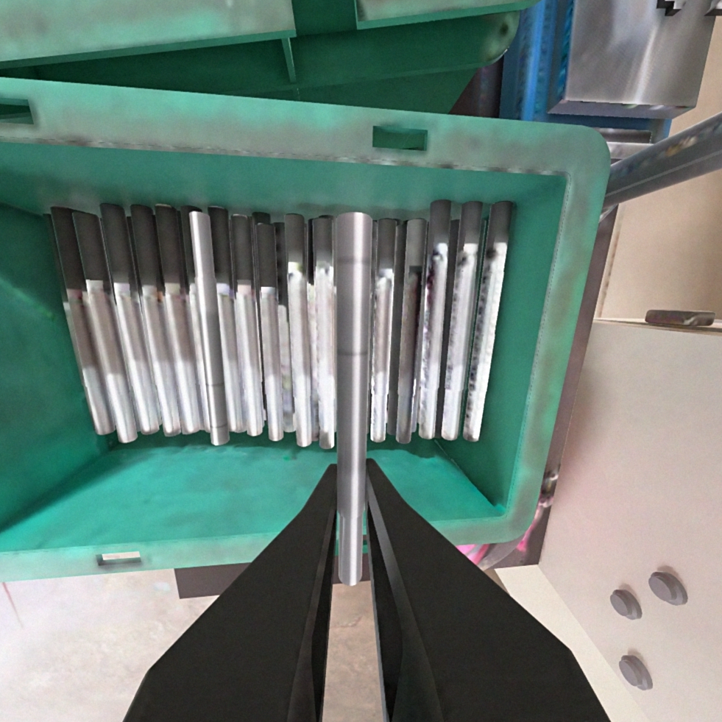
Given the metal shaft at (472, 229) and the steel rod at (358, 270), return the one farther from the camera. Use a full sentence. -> Between the metal shaft at (472, 229) and the steel rod at (358, 270), the one lying at greater depth is the metal shaft.
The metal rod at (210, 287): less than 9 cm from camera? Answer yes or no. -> No.
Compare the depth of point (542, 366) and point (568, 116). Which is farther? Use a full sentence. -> In terms of distance to the camera, between point (542, 366) and point (568, 116) the larger belongs to point (568, 116).
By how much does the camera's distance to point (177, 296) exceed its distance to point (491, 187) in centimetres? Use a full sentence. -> Point (177, 296) is more remote from the camera than point (491, 187) by 3.3 cm.
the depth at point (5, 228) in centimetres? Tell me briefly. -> Point (5, 228) has a depth from the camera of 15.5 cm.
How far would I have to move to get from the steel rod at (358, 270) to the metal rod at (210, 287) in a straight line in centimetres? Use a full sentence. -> The real-world distance between the steel rod at (358, 270) and the metal rod at (210, 287) is approximately 11.4 cm.
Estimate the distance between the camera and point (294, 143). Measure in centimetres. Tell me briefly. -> Point (294, 143) is at a depth of 10.7 cm.
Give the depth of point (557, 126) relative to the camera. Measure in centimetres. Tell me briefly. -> The camera depth at point (557, 126) is 11.5 cm.
